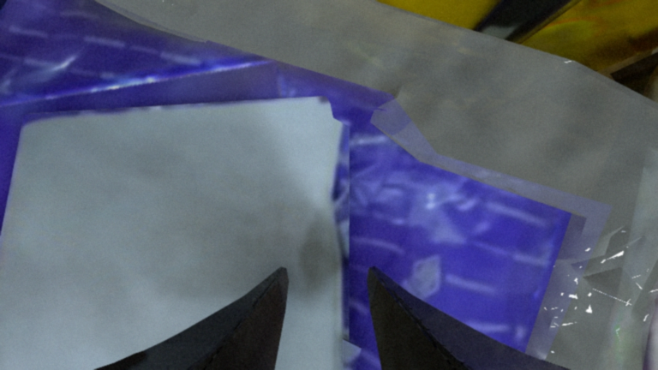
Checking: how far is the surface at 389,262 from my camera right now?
138 mm
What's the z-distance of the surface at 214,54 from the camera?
154 mm
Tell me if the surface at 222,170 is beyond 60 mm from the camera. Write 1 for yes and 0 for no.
1
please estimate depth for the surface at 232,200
136 mm
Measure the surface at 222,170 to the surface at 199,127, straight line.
28 mm
